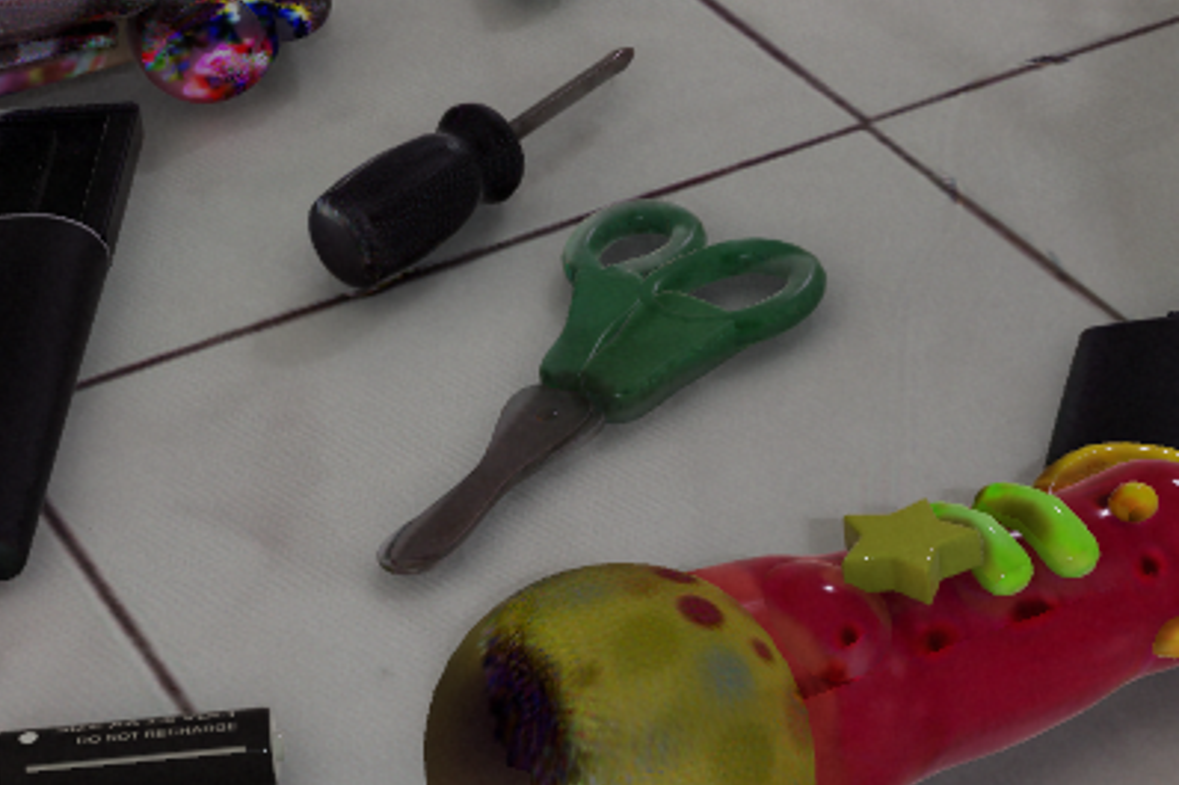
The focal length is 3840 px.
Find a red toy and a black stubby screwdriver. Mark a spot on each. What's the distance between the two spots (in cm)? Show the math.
Red toy: pixel (724, 724), depth: about 58.5 cm
Black stubby screwdriver: pixel (404, 217), depth: about 78.9 cm
Difference across the image: about 9.8 cm
Depth difference = 78.9 - 58.5 = 20.4 cm
Distance = sqrt(difference across the image^2 + depth difference^2) = sqrt(9.8^2 + 20.4^2) = 22.6 cm
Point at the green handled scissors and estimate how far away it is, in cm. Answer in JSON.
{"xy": [638, 339], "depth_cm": 75.5}
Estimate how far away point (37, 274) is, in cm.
79.6
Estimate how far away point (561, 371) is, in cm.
75.0
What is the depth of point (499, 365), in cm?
76.9
